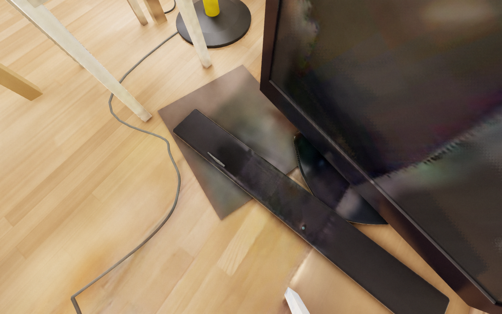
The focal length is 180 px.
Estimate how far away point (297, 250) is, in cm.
52.3
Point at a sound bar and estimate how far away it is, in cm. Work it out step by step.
Location: (344, 244)
Opposite edges: (298, 235), (323, 202)
Size in the image = √((323 - 298)² + (235 - 202)²) = 41 px
True size ≈ 11.8 cm
Depth = focal length × true size / size in the image = 180 × 11.8 / 41 = 51.8 cm
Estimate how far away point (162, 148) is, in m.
0.64
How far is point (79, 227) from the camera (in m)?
0.56
